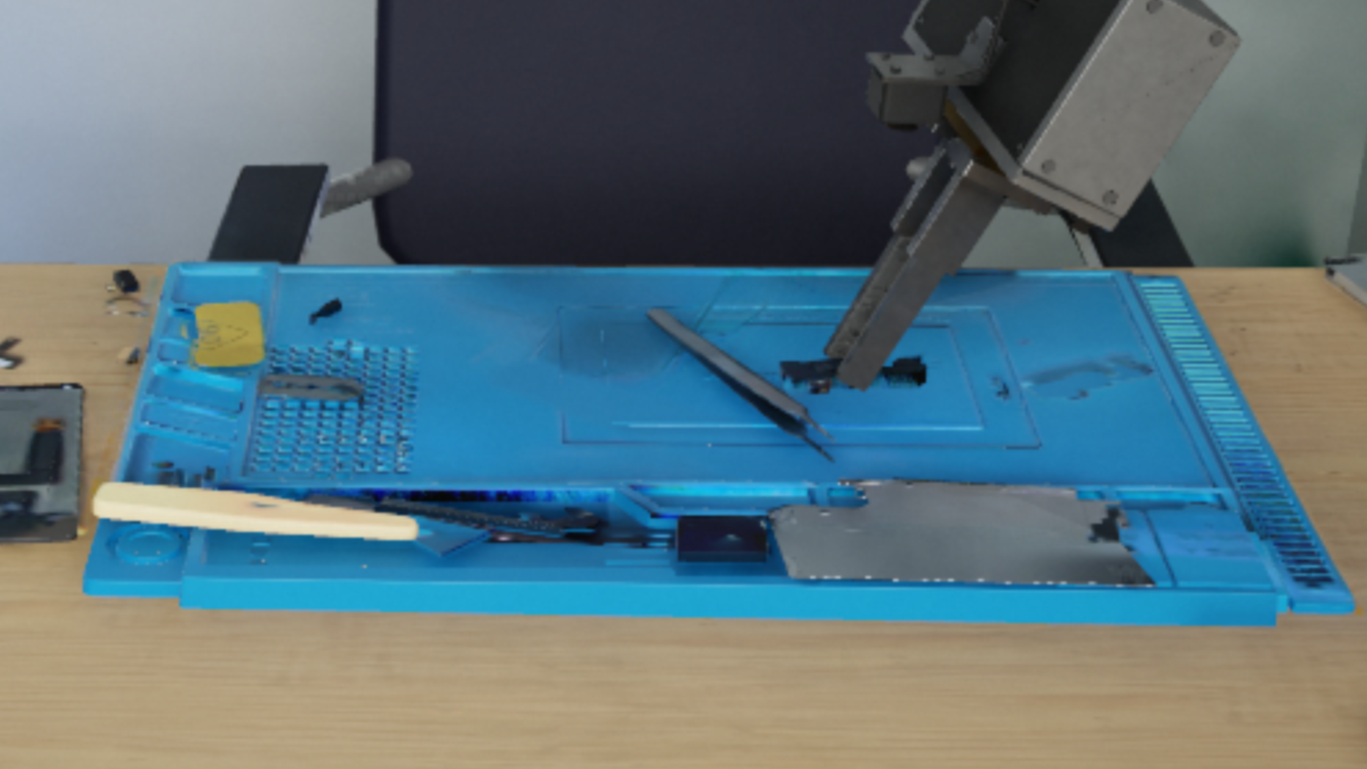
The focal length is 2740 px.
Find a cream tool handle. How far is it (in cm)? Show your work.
Location: (323, 522)
Edges: (94, 497), (418, 528)
Apparent size = sqrt((418 - 94)^2 + (528 - 497)^2) = 325 px
Physical size ≈ 12.1 cm
Distance = focal length * physical size / apparent size = 2740 * 12.1 / 325 = 102.0 cm
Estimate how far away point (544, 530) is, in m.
1.013
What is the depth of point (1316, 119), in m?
2.465
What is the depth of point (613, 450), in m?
1.082
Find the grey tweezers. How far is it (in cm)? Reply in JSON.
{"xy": [668, 323], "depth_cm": 118.2}
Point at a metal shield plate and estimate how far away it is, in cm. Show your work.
Location: (886, 541)
Edges: (772, 527), (1118, 534)
Apparent size = sqrt((1118 - 772)^2 + (534 - 527)^2) = 346 px
Physical size ≈ 12.5 cm
Distance = focal length * physical size / apparent size = 2740 * 12.5 / 346 = 99.0 cm
